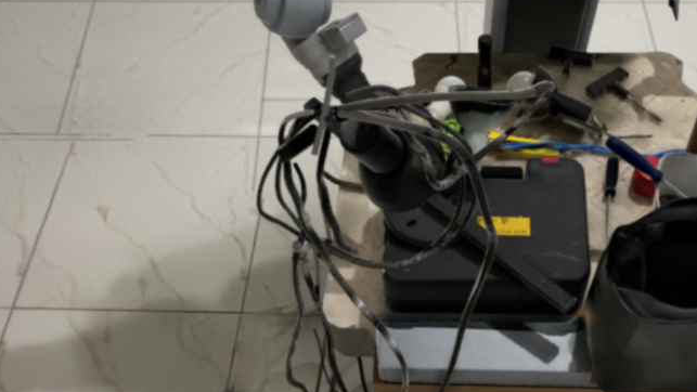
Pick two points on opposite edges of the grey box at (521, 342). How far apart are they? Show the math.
True size ≈ 10.2 cm
Edges: (521, 383), (522, 314)
Apparent size = √((522 − 521)² + (383 − 314)²) = 69 px
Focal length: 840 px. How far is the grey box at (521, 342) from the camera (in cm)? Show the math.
Depth = focal length × true size / apparent size = 840 × 10.2 / 69 = 124.2 cm
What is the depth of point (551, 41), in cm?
170.7
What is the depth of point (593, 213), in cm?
136.5
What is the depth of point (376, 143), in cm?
80.3
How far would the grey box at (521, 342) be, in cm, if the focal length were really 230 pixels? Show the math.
Depth = focal length × true size / apparent size = 230 × 10.2 / 69 = 34.0 cm
